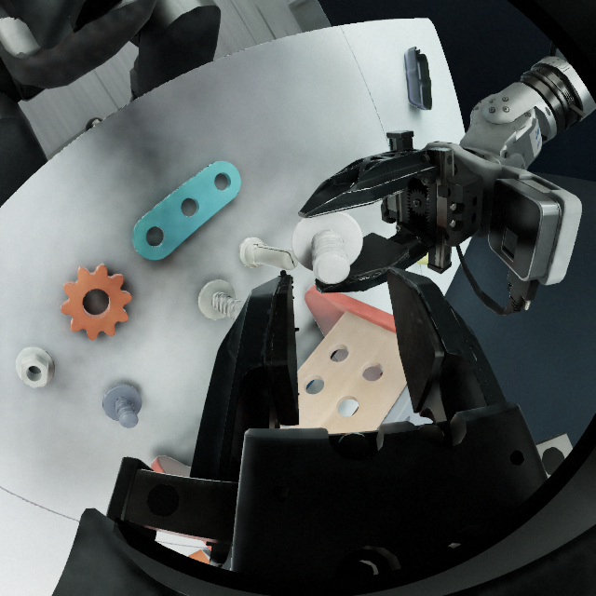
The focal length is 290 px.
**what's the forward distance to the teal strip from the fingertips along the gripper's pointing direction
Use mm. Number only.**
104

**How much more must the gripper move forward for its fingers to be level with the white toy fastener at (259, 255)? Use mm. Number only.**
119

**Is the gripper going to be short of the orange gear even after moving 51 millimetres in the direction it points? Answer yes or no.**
no

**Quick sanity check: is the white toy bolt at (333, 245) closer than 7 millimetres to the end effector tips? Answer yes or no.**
no

